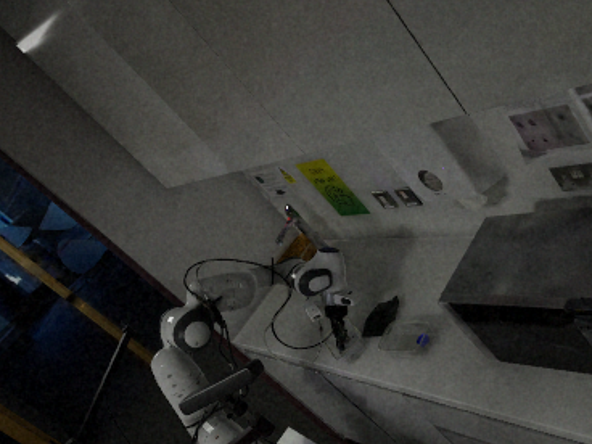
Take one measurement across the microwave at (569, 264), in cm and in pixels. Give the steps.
True span ≈ 37.3 cm
Opposite edges: (554, 369), (578, 207)
Apparent span = √((578 − 554)² + (369 − 207)²) = 164 px
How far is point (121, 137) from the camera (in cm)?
227.9
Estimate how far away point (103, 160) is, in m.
2.303
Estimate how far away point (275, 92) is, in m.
1.454
